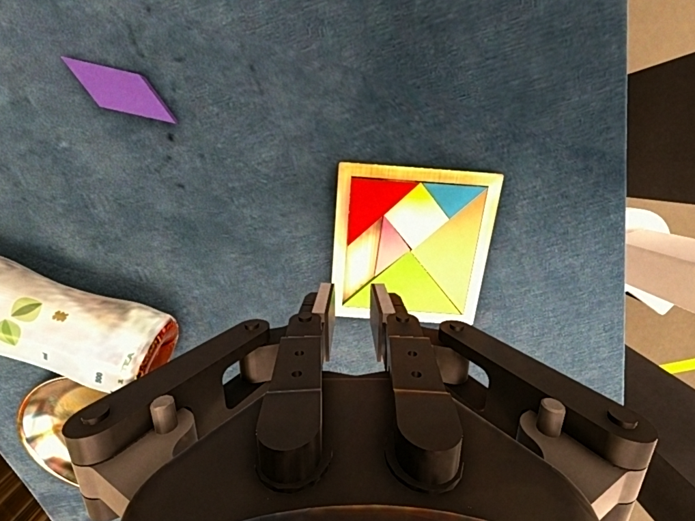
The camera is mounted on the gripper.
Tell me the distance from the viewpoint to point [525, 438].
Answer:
7.6 cm.
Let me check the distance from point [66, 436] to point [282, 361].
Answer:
4.6 cm.
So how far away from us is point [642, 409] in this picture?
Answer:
50.5 cm.
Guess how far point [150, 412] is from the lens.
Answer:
7.5 cm.
